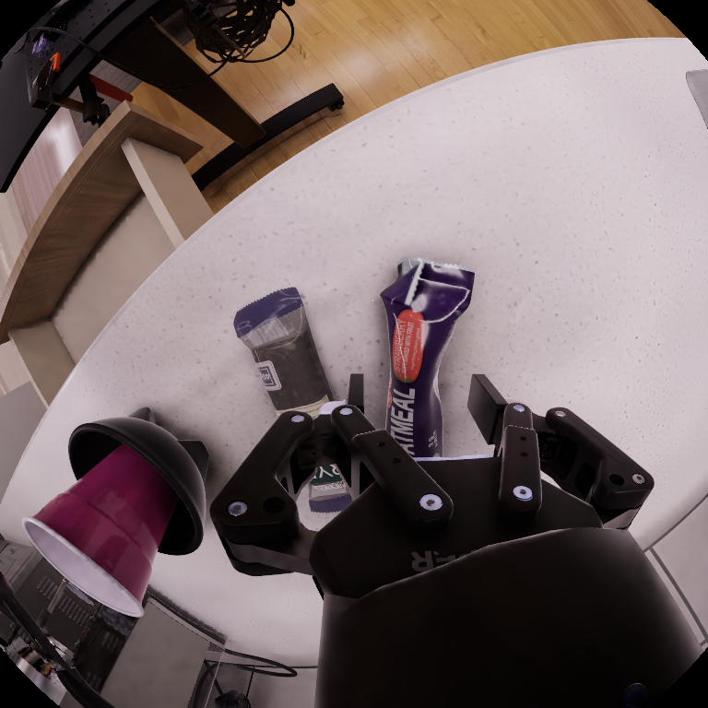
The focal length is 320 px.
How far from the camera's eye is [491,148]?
147 millimetres

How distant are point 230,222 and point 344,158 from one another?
7.6cm

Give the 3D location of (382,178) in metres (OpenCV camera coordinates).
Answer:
(0.016, -0.098, 0.157)

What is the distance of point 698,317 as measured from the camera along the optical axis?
16.6cm

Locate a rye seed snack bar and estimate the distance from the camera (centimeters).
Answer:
(260, 328), 17.7 centimeters

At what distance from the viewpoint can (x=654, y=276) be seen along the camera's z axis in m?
0.161

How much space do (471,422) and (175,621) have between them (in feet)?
1.727

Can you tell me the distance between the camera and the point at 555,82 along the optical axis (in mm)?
124

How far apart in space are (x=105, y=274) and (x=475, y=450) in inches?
19.42

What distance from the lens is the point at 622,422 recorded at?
0.661 feet

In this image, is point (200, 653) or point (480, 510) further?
point (200, 653)

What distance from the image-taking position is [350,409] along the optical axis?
121 mm

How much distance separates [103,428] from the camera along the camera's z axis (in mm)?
148

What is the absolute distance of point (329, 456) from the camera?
0.118m

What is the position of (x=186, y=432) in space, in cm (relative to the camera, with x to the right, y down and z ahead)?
(-13.0, 6.1, 21.8)

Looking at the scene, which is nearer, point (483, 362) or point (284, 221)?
point (284, 221)

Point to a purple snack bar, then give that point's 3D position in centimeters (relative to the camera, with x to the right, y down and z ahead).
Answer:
(422, 295), at (3.5, -2.9, 15.5)

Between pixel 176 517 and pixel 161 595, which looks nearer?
pixel 176 517

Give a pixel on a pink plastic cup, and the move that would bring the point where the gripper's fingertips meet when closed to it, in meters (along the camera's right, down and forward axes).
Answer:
(127,520), offset (-0.164, 0.078, -0.039)

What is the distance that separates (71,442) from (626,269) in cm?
41.6
